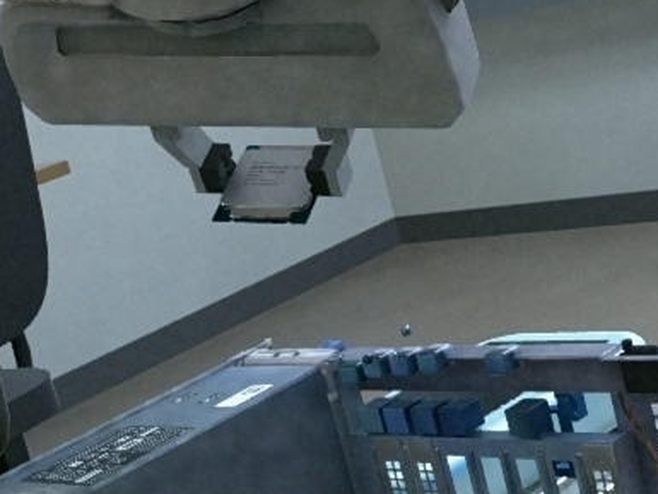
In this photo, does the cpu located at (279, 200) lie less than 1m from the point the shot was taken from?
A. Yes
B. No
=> A
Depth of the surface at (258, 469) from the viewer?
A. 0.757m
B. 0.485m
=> A
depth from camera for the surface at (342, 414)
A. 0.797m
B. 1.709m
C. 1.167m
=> A
